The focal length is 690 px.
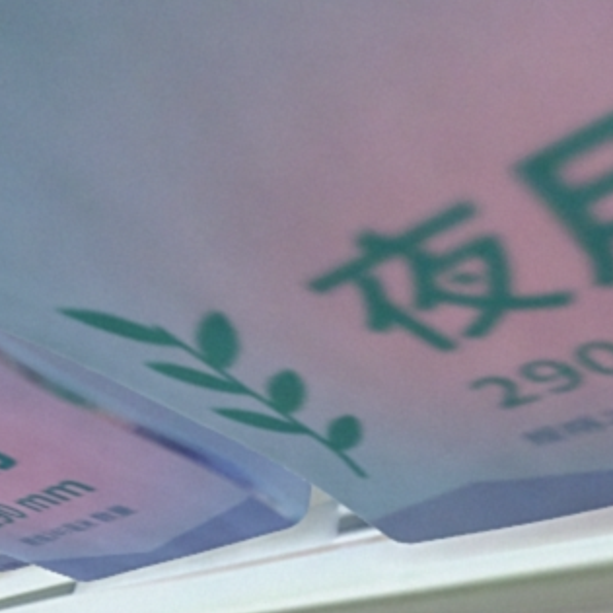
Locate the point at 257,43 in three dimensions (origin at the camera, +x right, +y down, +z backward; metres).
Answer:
(-0.003, -0.018, -0.052)

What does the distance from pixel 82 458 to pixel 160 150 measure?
0.339ft

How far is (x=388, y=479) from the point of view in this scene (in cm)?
11.2

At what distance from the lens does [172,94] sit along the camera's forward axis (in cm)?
5.6

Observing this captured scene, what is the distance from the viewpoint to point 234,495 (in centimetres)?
15.5

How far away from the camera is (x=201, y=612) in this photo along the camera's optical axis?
18.3 centimetres

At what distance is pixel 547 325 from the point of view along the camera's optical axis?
0.230ft

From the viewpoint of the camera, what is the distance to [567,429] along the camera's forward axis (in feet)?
0.289

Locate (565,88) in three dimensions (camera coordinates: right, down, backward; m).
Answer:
(0.018, -0.015, -0.049)

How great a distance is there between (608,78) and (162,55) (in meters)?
0.032

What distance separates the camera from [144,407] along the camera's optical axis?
0.140m

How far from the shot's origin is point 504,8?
0.046 m

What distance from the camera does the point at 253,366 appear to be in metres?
0.087

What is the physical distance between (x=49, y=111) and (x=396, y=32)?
0.029 m

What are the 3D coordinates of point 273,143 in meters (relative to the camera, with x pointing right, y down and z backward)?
(-0.002, -0.012, -0.057)
